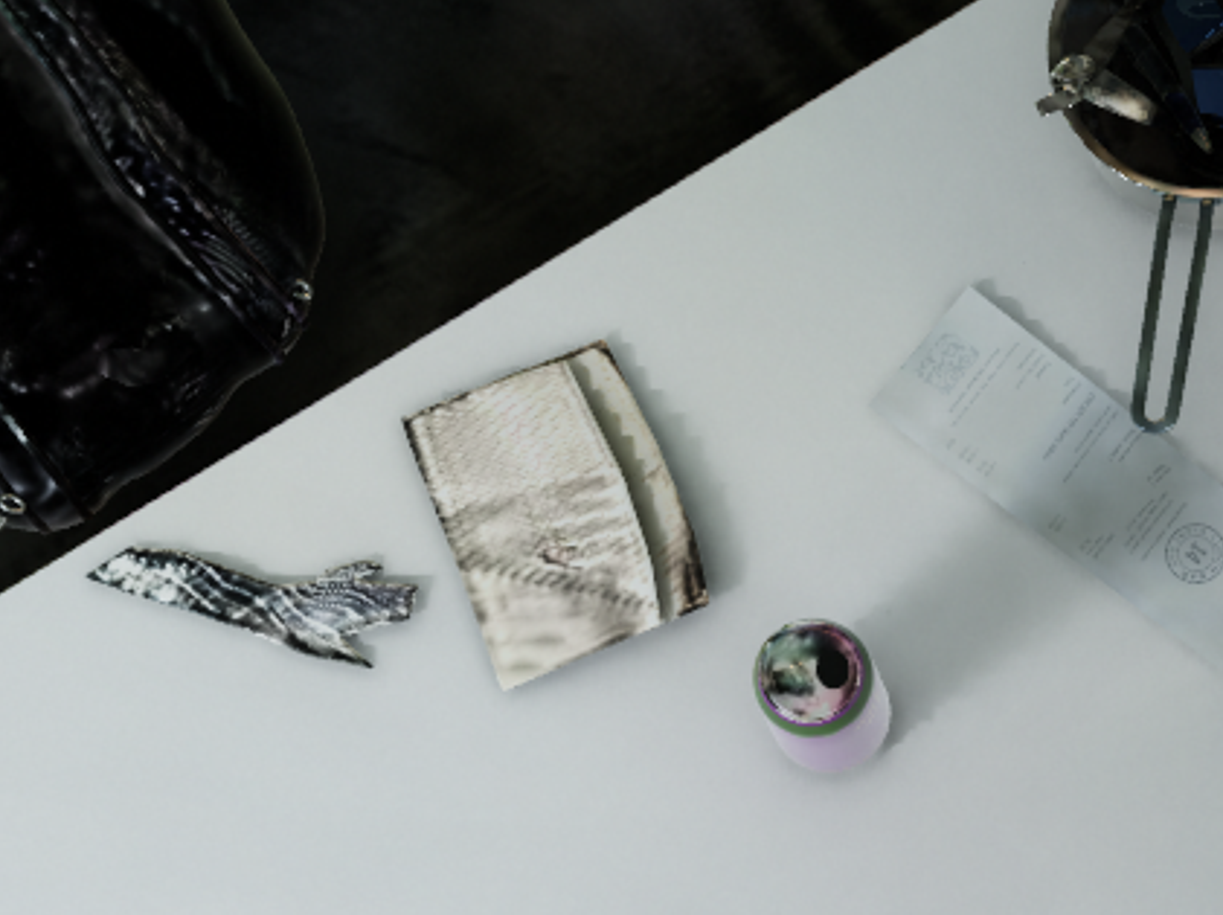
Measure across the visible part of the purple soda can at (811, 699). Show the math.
Actual span ≈ 6.5 cm
Opposite edges: (767, 722), (875, 668)
Apparent span = √((875 - 767)² + (722 - 668)²) = 121 px
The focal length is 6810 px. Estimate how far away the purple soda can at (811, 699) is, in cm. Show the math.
Distance = focal length × actual span / apparent span = 6810 × 6.5 / 121 = 365.8 cm
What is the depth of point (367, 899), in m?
3.766
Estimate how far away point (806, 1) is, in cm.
407.3
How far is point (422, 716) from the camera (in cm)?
378.6
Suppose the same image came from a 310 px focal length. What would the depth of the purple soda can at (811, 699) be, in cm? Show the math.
Distance = focal length × actual span / apparent span = 310 × 6.5 / 121 = 16.7 cm
